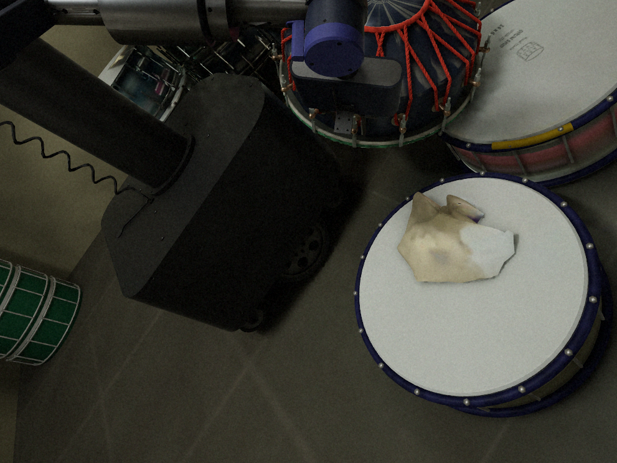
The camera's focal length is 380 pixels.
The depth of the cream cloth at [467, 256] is 24 inches.
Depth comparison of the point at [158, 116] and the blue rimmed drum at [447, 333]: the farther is the point at [158, 116].
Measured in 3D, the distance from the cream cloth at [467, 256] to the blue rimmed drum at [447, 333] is 5 inches.
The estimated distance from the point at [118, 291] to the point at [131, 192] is 38 inches.
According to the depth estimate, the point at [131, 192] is 45 inches from the camera.
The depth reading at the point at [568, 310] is 20 inches.
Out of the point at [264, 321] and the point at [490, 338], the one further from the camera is the point at [264, 321].
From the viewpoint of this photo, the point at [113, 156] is 35 inches away.
